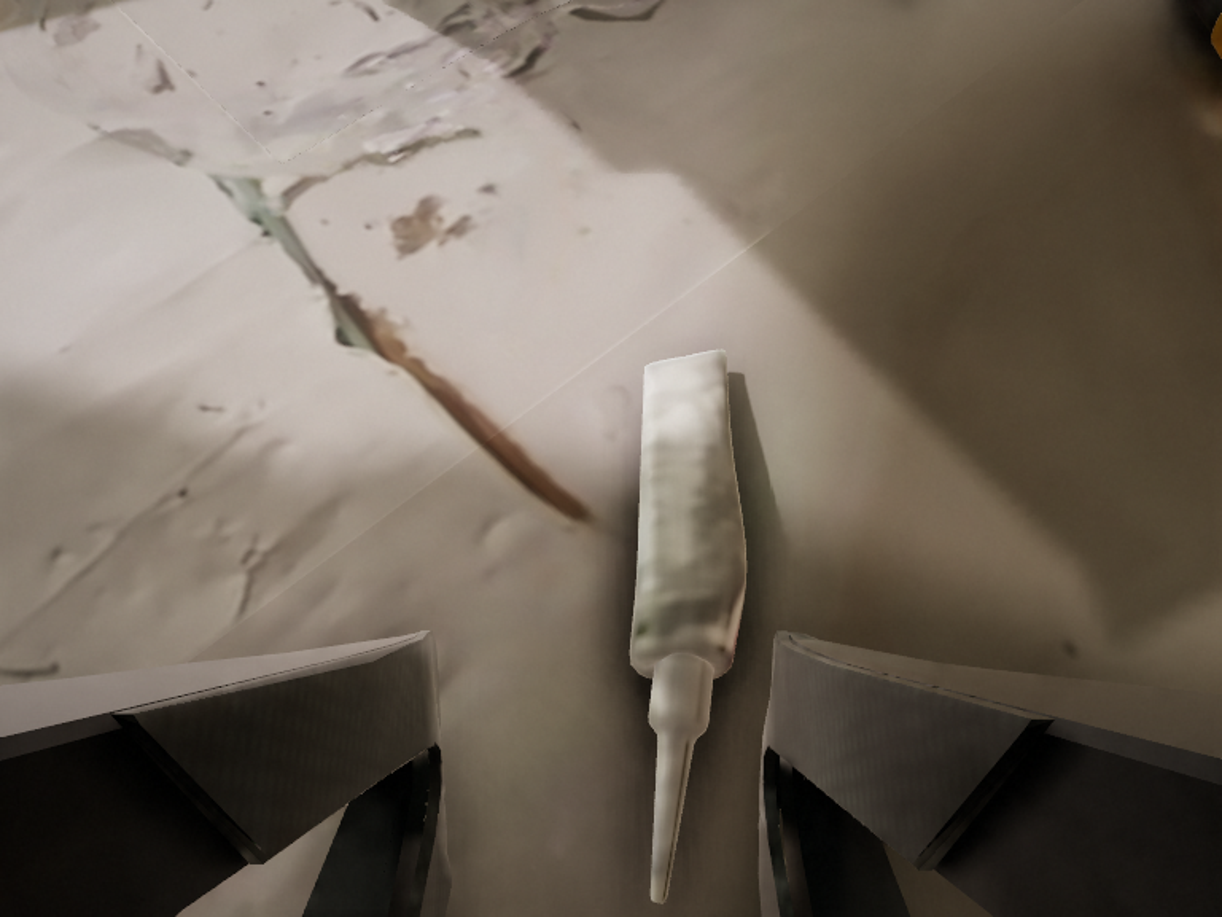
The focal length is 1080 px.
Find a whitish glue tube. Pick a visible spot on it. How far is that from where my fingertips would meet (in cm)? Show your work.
Where the fingertips would meet: at (598, 701), depth ~ 10.1 cm
Whitish glue tube: at (677, 578), depth ~ 13.3 cm
Ahead = object depth - fingertip depth = 13.3 - 10.1 = 3.2 cm
Right of the fingertips ~ 0.9 cm
Down from the fingertips ~ -0.8 cm
Total distance = sqrt(ahead**2 + right**2 + down**2) = sqrt(3.2**2 + 0.9**2 + (-0.8)**2) = 3.4 cm
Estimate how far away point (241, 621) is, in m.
0.143
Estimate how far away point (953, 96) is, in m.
0.188
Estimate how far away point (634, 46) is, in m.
0.197
